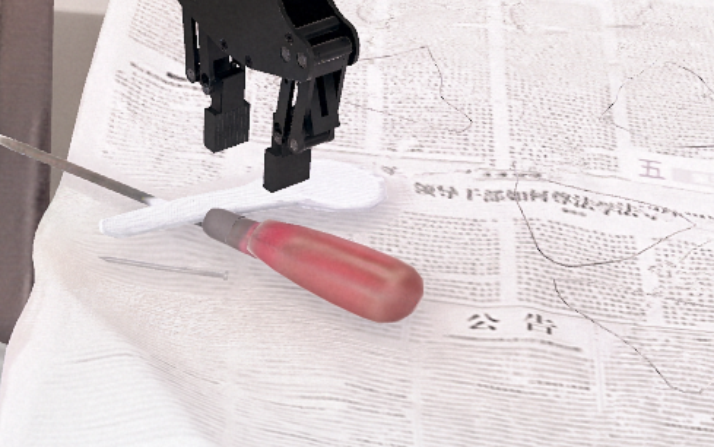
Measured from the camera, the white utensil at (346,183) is 1034 millimetres away.
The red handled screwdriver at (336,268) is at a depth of 947 millimetres.
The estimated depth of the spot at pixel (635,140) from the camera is 1112 millimetres.
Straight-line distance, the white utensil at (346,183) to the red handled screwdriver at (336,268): 94 millimetres.
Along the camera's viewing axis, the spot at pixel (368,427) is 889 millimetres out.
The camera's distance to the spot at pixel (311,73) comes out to 927 millimetres.
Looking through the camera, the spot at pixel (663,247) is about 1030 millimetres away.
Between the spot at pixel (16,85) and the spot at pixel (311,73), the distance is 347 millimetres.
